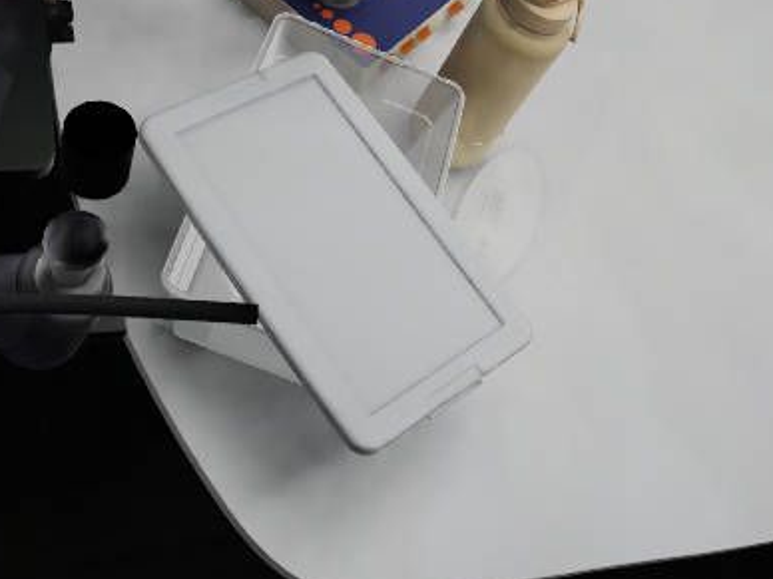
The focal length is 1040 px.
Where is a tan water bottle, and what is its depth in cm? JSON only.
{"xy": [518, 56], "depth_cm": 95.8}
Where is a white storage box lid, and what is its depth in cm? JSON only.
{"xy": [311, 261], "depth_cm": 85.7}
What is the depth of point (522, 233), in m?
1.093
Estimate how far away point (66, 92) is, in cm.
101.0
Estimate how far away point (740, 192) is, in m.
1.230
